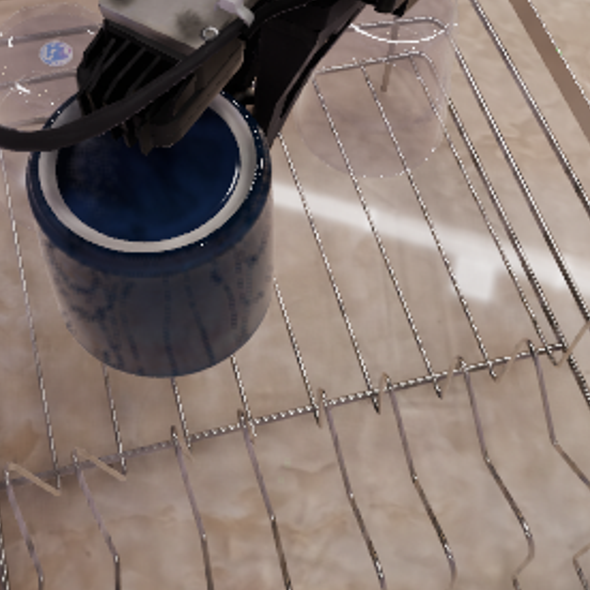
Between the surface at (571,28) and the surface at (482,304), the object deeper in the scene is the surface at (571,28).
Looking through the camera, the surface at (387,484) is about 45.5 cm away.
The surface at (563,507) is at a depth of 45.9 cm.
